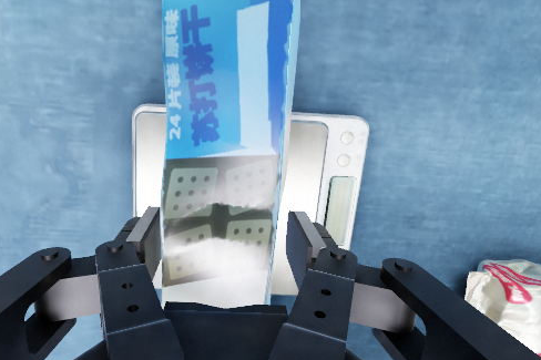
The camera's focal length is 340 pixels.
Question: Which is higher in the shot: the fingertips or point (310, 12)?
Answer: point (310, 12)

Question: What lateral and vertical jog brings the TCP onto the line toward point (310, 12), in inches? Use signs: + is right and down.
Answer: 1.7, -3.9

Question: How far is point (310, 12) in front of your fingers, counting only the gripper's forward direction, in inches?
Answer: 1.8

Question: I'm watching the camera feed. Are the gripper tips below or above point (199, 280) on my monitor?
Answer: above

